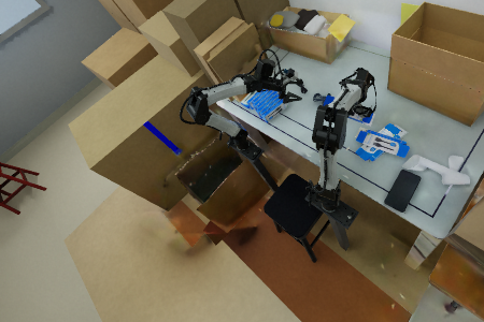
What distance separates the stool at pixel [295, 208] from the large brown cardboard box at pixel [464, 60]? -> Approximately 3.3 feet.
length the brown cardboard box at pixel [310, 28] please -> Approximately 1.6 feet.
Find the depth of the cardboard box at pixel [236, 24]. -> Approximately 4.7 feet.
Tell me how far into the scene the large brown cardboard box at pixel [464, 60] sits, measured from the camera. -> Approximately 3.2 feet.
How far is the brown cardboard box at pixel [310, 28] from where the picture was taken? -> Approximately 5.0 feet.
